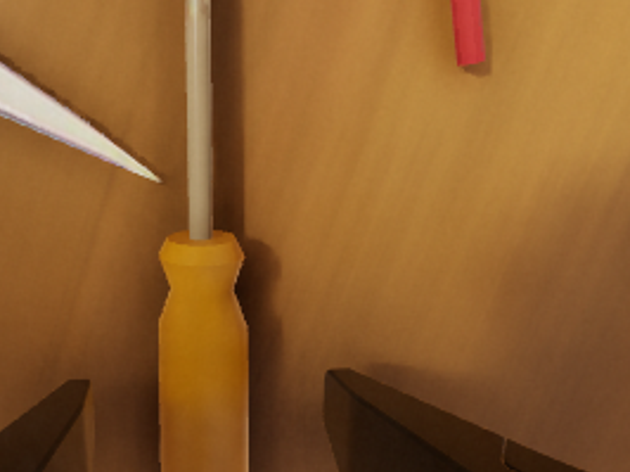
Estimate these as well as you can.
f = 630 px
Seen from the camera, the screwdriver near (204, 430) lies at a depth of 10.7cm.
A straight line from the screwdriver near (204, 430) to the spot at pixel (394, 397) would be 3.3cm long.
The spot at pixel (15, 110) sits 9.6cm from the camera.
Seen from the camera, the spot at pixel (399, 394) lies at a depth of 9.9cm.
